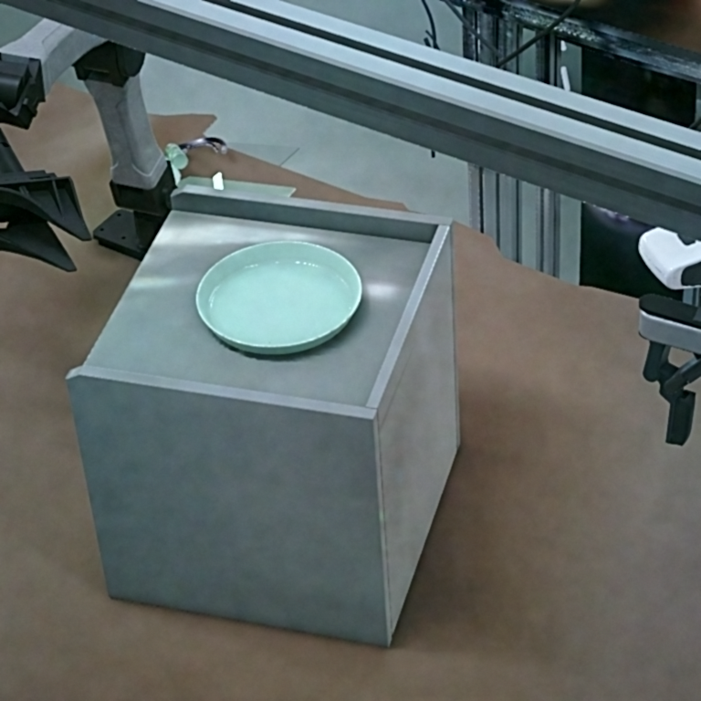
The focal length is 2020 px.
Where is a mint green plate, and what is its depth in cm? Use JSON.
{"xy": [301, 296], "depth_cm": 228.0}
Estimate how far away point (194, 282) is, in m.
2.31
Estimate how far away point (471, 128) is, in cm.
109.6
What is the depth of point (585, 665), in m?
2.28
